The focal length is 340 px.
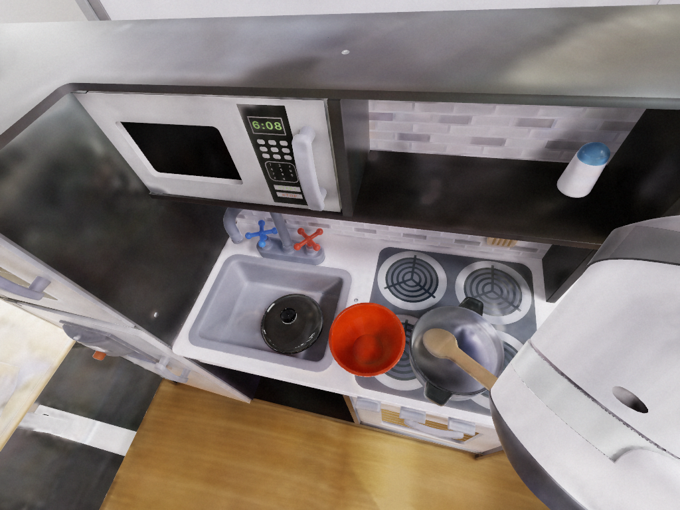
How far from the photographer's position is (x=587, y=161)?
1.138 ft

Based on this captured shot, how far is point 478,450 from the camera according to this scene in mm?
775

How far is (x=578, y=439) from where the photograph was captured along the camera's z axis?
17.5 centimetres

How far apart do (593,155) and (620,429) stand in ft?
0.930

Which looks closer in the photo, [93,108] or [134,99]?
[134,99]

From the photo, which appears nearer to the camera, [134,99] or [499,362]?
[134,99]

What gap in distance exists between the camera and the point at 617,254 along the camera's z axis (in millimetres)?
189

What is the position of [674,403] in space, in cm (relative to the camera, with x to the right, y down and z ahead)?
(15.6, 6.9, 15.7)

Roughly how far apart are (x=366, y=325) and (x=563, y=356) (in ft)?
1.170

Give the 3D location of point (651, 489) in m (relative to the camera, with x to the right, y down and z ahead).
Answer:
(0.146, 0.109, 0.157)

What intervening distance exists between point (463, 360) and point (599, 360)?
0.292 meters

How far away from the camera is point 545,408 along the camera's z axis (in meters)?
0.187

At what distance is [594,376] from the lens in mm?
174

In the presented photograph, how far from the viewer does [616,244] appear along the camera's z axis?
19.5 cm

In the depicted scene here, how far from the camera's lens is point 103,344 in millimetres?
568

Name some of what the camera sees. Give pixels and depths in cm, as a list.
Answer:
- white shaker [574,181]: 36.8 cm
- faucet [232,230]: 51.8 cm
- black pot lid [285,329]: 60.9 cm
- wooden utensil [445,340]: 48.8 cm
- pale kitchen panel [93,339]: 55.9 cm
- orange bowl [360,325]: 53.0 cm

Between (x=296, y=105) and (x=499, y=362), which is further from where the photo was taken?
(x=499, y=362)

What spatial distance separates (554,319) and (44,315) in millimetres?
770
